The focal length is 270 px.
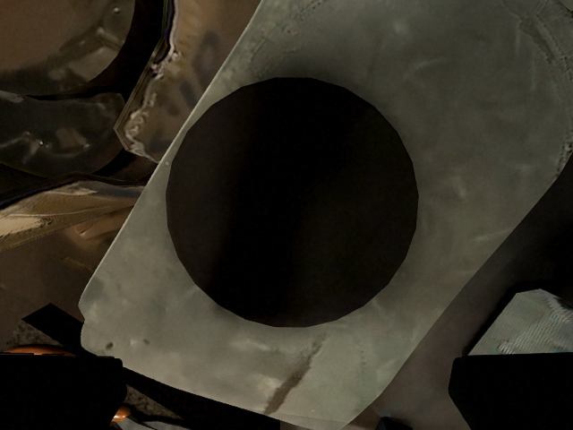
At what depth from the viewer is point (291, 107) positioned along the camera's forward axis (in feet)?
0.30

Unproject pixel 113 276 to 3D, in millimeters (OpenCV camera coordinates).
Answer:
(-68, 24, 106)

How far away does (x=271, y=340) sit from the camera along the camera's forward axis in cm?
11.0

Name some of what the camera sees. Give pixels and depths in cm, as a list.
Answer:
- black disc [245, 179]: 9.3 cm

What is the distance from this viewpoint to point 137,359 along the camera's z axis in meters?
0.11

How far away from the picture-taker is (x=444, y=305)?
107 millimetres

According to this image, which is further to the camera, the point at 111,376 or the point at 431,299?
the point at 431,299

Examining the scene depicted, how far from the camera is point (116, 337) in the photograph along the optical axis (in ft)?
0.36

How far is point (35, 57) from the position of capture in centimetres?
19.9

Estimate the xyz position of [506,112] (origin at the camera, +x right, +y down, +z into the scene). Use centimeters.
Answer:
(7.8, -3.6, 9.6)

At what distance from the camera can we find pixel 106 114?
0.26 meters

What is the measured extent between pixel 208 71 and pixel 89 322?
0.25 metres

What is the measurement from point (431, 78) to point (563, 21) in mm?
47

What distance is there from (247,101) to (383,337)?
10.4cm

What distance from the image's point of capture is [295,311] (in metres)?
0.10

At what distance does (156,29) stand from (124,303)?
28.9 cm

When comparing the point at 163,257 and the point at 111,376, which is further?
the point at 163,257

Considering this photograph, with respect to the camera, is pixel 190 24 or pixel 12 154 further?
pixel 12 154
